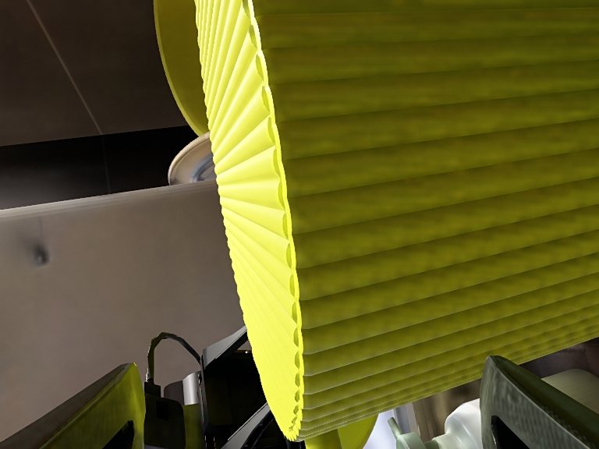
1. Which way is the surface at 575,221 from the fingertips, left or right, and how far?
3.4 inches to the right.
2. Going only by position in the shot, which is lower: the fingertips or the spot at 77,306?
The fingertips.
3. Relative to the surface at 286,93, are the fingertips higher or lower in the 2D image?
Lower.
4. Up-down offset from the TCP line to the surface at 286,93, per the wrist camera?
2.3 inches up.
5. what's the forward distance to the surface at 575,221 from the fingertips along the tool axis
2.1 inches.
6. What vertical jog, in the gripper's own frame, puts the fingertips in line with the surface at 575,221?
0.6 inches up.
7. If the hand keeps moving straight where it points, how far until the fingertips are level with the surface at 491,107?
2.1 inches.
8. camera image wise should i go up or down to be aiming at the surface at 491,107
Up.
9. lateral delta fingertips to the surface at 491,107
2.1 inches to the right.
